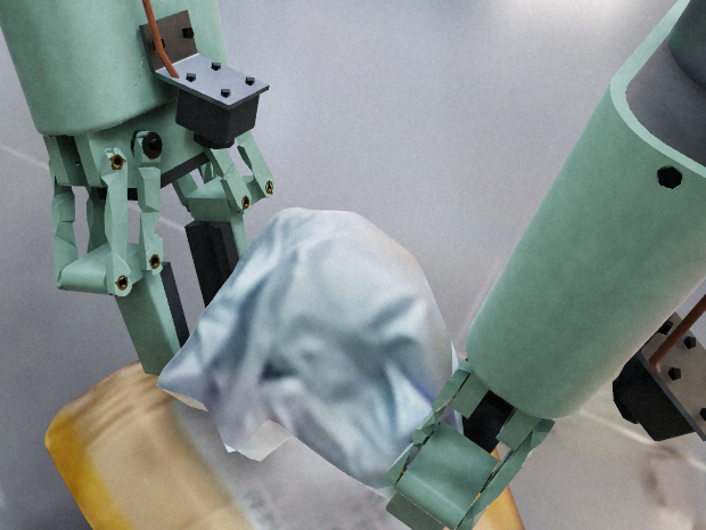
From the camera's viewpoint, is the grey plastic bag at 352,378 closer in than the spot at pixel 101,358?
yes
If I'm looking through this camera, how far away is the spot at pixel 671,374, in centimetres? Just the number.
26.7
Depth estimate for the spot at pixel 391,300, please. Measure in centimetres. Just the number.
34.0
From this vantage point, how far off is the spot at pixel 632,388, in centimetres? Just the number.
27.4
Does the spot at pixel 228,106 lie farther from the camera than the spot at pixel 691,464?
no
